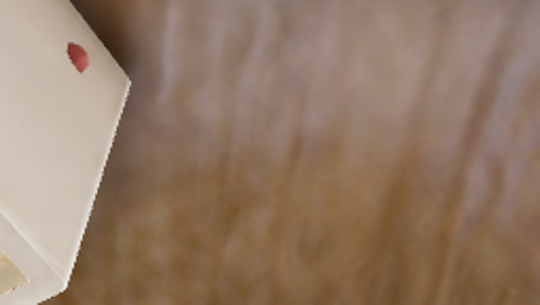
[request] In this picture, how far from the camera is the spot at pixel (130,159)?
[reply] I'd estimate 9.6 in.
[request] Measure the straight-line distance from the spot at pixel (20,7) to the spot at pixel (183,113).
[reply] Close to 1.7 in.
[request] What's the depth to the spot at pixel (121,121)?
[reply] It's roughly 9.4 in from the lens.
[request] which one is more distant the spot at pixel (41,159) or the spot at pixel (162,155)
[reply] The more distant is the spot at pixel (162,155).
